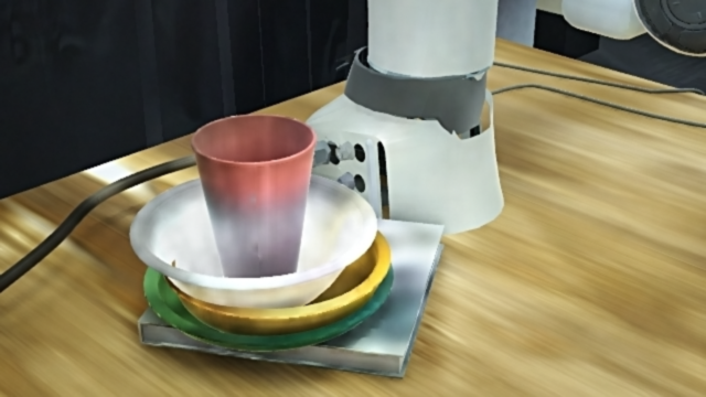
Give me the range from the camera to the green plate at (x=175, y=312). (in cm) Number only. 79.7
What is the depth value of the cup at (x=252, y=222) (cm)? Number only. 74.5
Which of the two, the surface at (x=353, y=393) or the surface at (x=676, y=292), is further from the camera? surface at (x=676, y=292)
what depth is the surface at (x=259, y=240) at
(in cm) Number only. 75.4
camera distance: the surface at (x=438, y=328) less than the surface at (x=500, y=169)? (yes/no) Yes.
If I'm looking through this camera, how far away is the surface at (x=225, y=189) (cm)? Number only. 73.3
